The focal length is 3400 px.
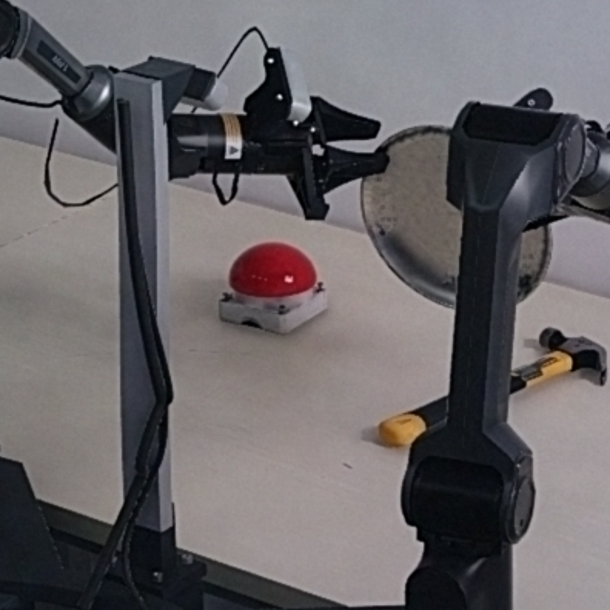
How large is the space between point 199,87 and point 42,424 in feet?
2.034

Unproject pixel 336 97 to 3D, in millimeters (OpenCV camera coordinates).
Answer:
(34, -223, 3659)

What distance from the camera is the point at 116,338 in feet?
11.330

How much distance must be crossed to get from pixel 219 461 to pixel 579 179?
20.38 inches

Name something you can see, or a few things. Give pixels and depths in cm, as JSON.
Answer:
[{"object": "red button", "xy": [278, 271], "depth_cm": 344.1}]

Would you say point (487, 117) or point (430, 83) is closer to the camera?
point (487, 117)

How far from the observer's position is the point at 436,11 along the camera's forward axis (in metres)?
3.533

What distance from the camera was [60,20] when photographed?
388.6cm

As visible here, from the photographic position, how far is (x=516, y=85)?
3.498 m

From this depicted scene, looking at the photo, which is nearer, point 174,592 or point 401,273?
point 174,592

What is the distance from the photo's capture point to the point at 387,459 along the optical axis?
10.404ft

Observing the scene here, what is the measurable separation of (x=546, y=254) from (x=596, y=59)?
1.036 feet

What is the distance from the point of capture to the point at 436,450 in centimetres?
270.7

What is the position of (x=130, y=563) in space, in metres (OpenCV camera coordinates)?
(-0.150, 0.222, 2.922)

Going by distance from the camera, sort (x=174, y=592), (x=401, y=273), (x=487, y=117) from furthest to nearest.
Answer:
1. (x=401, y=273)
2. (x=174, y=592)
3. (x=487, y=117)

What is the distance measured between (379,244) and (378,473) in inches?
9.90

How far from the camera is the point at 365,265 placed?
361.3 centimetres

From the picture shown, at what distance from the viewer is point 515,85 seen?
3499mm
